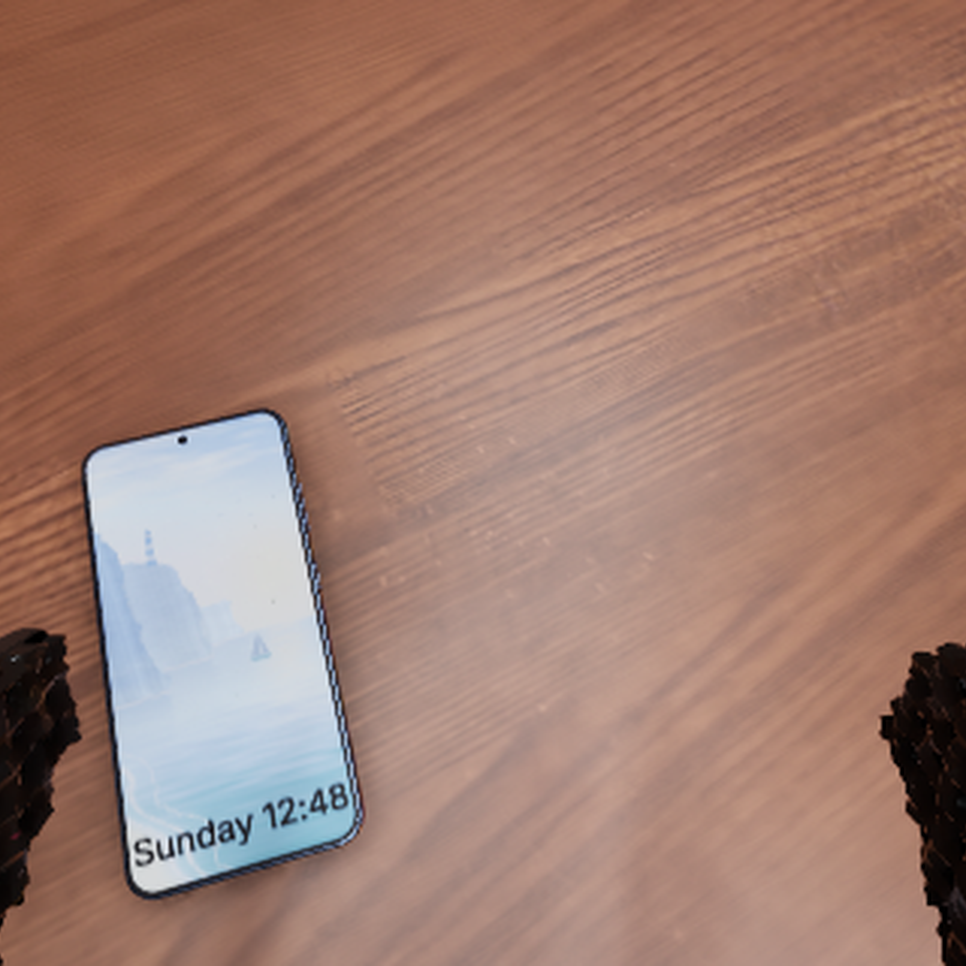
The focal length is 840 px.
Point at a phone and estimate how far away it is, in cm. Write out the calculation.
Location: (218, 620)
Edge pixels: (163, 429), (250, 871)
Apparent size = √((250 − 163)² + (871 − 429)²) = 450 px
Actual size ≈ 15.8 cm
Depth = focal length × actual size / apparent size = 840 × 15.8 / 450 = 29.5 cm
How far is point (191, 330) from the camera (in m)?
0.338
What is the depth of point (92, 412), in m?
0.324
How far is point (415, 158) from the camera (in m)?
0.373
